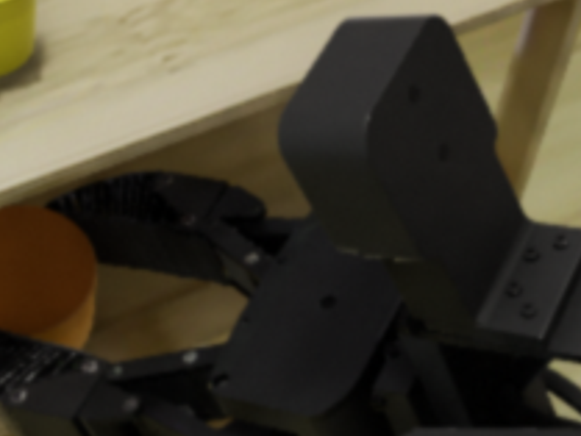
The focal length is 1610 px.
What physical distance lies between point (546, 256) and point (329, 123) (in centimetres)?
8.1

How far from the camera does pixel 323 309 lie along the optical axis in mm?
483

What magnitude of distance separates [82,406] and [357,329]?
9.6cm

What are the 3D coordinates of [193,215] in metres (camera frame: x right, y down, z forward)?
(-0.033, -0.001, 0.553)

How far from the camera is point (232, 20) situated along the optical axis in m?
0.516

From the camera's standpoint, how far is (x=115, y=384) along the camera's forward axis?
51.2cm

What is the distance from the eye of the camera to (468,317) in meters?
0.421

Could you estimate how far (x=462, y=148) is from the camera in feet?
1.352

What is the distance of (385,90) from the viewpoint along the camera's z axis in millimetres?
383

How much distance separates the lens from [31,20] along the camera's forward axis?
0.481 meters

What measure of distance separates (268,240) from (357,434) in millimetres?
96

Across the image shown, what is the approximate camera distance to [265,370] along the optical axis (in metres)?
0.474

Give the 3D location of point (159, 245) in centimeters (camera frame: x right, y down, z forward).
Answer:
(-4.6, 1.0, 56.2)

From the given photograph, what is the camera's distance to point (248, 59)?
50.6cm

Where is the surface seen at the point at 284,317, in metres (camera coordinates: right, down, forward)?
(-0.002, 0.030, 0.486)
